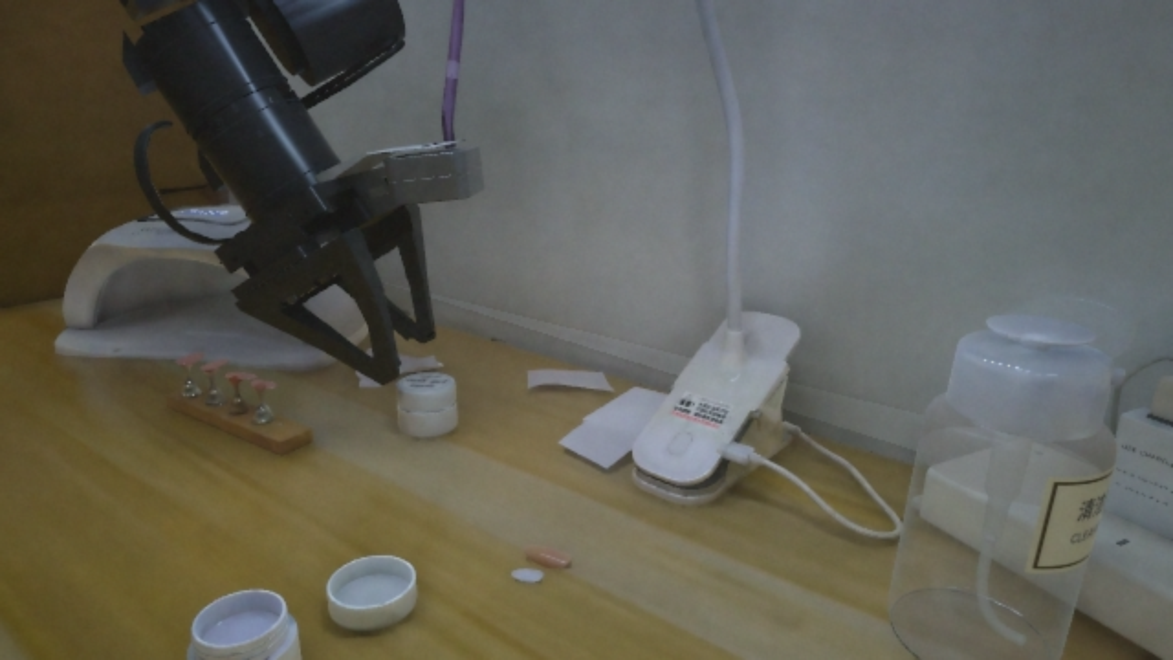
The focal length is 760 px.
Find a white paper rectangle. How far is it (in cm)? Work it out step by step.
Position in the image: (585, 378)
Endpoints: (527, 378), (608, 381)
Apparent size = √((608 - 527)² + (381 - 378)²) = 81 px
Actual size ≈ 5.4 cm
Depth = focal length × actual size / apparent size = 760 × 5.4 / 81 = 50.7 cm
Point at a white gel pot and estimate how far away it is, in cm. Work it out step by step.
Position in the image: (429, 398)
Endpoints: (395, 392), (456, 392)
Apparent size = 456 - 395 = 61 px
Actual size ≈ 3.4 cm
Depth = focal length × actual size / apparent size = 760 × 3.4 / 61 = 42.4 cm
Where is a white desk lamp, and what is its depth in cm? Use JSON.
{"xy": [730, 378], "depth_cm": 40.1}
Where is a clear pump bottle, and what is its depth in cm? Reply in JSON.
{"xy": [988, 528], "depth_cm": 24.3}
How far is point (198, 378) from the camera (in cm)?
51.9
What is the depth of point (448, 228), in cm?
60.6
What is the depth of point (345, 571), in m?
0.300
